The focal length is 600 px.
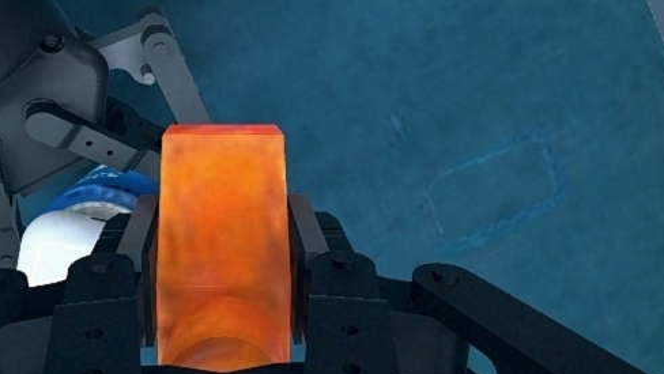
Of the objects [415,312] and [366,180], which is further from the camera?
[366,180]

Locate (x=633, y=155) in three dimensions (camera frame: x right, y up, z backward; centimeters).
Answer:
(17.8, 1.9, -38.3)

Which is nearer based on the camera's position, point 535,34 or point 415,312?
point 415,312

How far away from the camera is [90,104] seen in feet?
0.692

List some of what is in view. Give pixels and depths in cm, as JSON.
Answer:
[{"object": "orange block", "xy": [211, 199], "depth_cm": 13.6}]

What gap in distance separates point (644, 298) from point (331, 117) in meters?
0.232

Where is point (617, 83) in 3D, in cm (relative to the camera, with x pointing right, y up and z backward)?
(16.4, 6.1, -37.1)

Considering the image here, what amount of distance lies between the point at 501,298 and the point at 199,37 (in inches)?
10.16

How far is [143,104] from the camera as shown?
0.325 metres

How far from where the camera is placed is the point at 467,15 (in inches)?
13.64

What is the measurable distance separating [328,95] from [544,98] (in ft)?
0.417

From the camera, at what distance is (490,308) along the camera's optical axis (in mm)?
105

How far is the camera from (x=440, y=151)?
1.185 ft

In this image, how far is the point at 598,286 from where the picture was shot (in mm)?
398

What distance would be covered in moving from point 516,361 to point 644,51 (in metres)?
0.331

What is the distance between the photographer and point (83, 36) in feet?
0.689

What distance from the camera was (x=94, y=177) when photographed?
0.246 meters

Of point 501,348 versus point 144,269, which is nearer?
point 501,348
